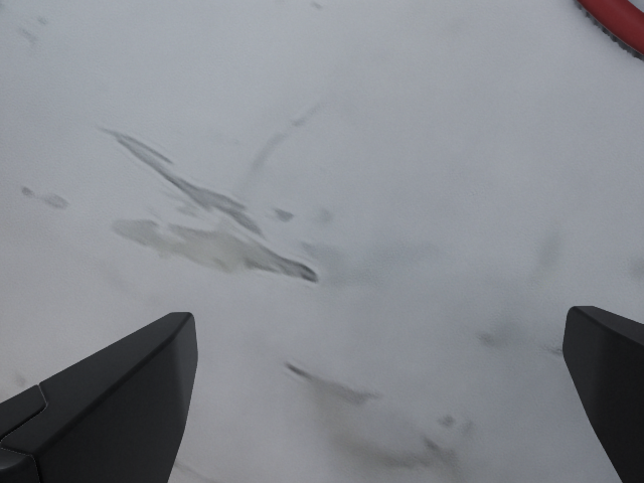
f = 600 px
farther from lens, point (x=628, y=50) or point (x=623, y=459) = Point (x=628, y=50).
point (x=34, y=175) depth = 17.3 centimetres.
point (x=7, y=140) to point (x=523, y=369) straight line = 16.4 centimetres.
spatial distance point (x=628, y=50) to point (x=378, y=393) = 12.3 centimetres.
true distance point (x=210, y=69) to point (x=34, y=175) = 6.0 centimetres.
